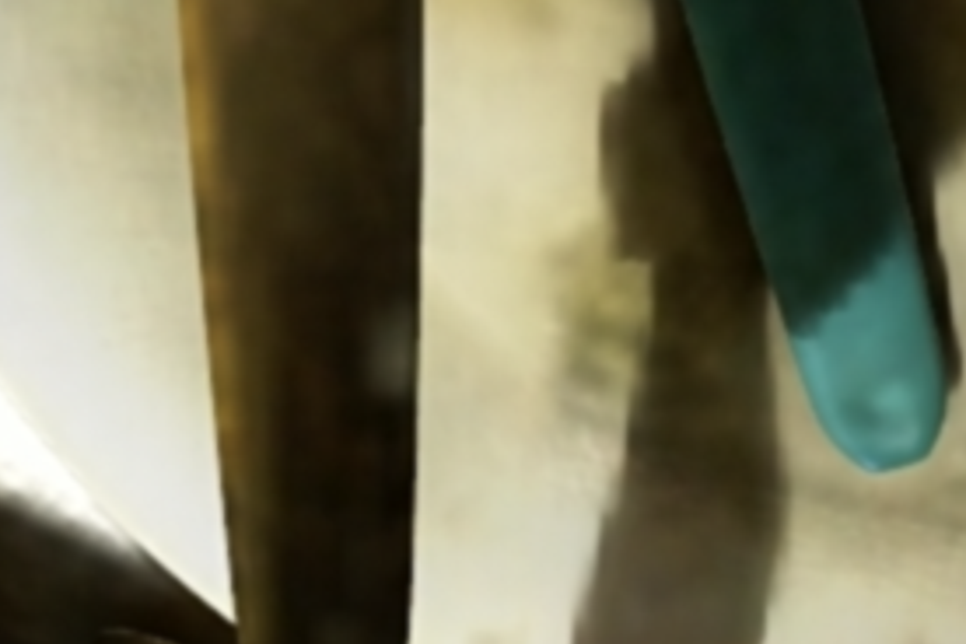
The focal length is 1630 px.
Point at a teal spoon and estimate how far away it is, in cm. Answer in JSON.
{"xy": [785, 12], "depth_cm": 16.0}
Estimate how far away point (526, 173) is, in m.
0.18
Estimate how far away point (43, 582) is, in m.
0.24
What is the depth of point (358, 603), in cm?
12.8
